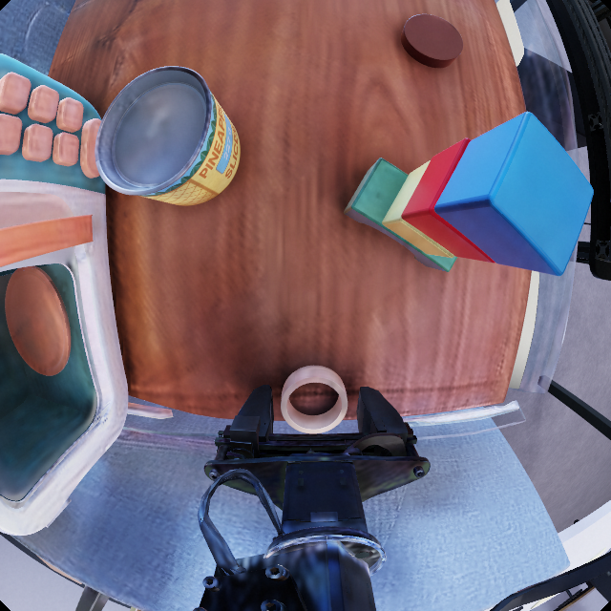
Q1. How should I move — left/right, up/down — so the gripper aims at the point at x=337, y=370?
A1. 1.4 cm to the right, 1.7 cm up

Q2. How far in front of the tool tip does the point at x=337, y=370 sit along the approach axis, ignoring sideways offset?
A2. 1.2 cm

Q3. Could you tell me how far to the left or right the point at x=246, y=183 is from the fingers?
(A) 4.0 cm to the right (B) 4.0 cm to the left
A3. (B)

